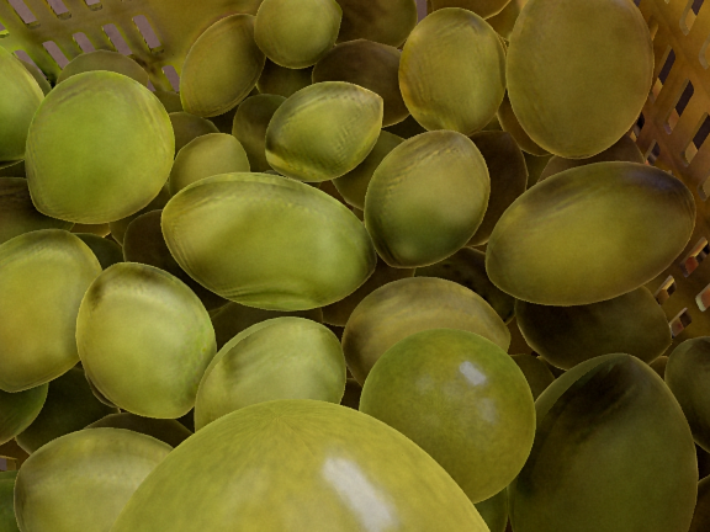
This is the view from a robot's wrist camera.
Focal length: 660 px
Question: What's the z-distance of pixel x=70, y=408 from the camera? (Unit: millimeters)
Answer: 306 millimeters.

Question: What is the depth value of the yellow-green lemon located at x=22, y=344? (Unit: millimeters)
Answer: 245 millimeters.

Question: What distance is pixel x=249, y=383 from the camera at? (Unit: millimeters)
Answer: 220 millimeters.

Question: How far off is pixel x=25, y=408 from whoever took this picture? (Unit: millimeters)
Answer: 281 millimeters.

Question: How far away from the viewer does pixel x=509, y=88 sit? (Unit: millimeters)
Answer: 261 millimeters.

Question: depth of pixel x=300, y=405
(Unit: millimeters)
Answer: 67 millimeters.

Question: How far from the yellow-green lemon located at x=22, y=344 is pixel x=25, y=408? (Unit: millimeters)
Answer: 50 millimeters.

